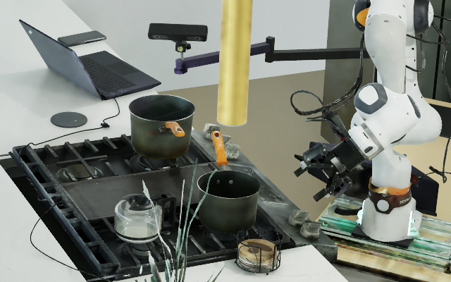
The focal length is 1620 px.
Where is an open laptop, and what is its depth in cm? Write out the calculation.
Position in the image: (107, 70)
Edges: (24, 30), (134, 92)
Span in the image = √((134 - 24)² + (92 - 30)²) = 126 px
True span ≈ 40.9 cm
Distance = focal length × true span / span in the image = 1620 × 40.9 / 126 = 525.9 cm
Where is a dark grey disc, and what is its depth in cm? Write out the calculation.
Position in the image: (68, 120)
Edges: (50, 119), (87, 119)
Span in the image = 87 - 50 = 37 px
True span ≈ 11.0 cm
Distance = focal length × true span / span in the image = 1620 × 11.0 / 37 = 481.6 cm
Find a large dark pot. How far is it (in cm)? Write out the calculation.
Position in the image: (163, 139)
Edges: (131, 126), (191, 126)
Span in the image = 191 - 131 = 60 px
True span ≈ 17.3 cm
Distance = focal length × true span / span in the image = 1620 × 17.3 / 60 = 467.1 cm
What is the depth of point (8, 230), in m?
4.284
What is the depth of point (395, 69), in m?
4.269
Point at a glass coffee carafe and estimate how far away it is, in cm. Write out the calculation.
Position in the image: (126, 215)
Edges: (114, 219), (175, 217)
Span in the image = √((175 - 114)² + (219 - 217)²) = 61 px
True span ≈ 16.6 cm
Distance = focal length × true span / span in the image = 1620 × 16.6 / 61 = 440.9 cm
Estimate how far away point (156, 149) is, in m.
4.618
